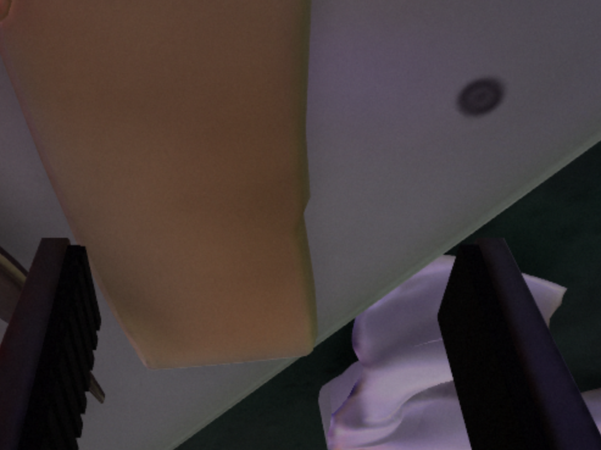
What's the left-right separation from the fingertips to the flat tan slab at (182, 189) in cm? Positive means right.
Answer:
-1.7
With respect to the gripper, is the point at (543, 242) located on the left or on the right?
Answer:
right
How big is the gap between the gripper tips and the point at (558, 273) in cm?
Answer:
16.3
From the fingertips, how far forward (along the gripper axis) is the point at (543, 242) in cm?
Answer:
7.7
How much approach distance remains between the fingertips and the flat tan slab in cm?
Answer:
1.9
